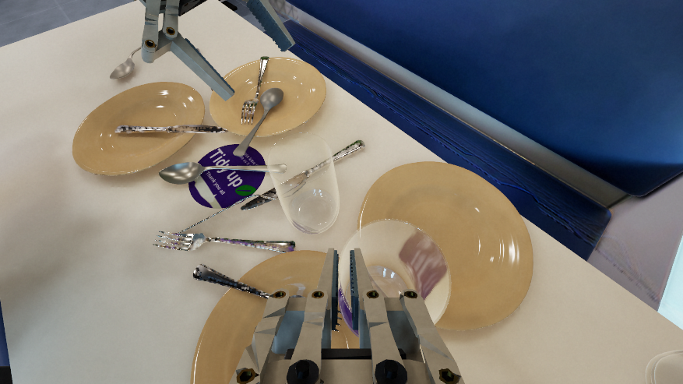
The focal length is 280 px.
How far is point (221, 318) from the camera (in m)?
0.319
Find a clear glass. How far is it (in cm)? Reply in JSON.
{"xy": [288, 169], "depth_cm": 36.1}
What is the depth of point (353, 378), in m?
0.094
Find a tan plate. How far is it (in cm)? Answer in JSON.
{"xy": [131, 158], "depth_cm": 46.6}
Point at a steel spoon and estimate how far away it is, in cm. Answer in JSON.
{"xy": [181, 174], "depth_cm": 45.9}
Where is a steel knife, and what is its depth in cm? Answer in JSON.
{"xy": [197, 130], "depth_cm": 48.5}
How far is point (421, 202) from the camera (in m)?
0.414
